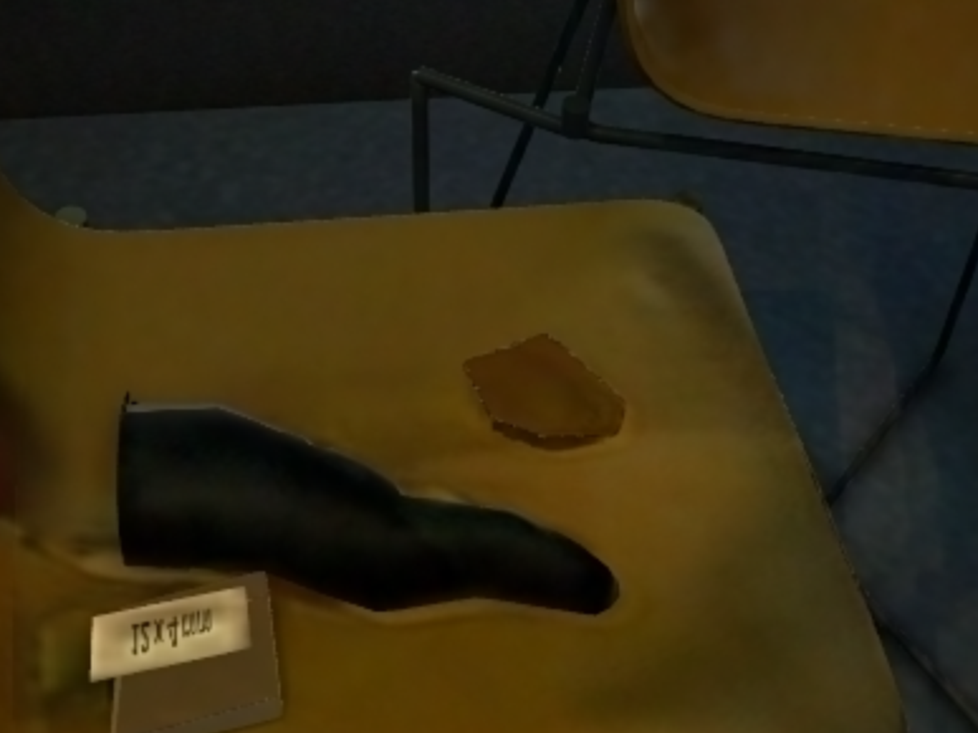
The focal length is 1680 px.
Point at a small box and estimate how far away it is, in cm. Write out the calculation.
Location: (178, 648)
Opposite edges: (114, 683), (275, 642)
Size in pixels = √((275 - 114)² + (683 - 642)²) = 166 px
Actual size ≈ 7.1 cm
Depth = focal length · actual size / size in pixels = 1680 · 7.1 / 166 = 71.9 cm
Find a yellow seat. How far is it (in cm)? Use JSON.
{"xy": [905, 3], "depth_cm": 113.1}
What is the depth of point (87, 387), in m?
0.872
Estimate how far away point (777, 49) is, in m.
1.065
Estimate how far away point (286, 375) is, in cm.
89.7
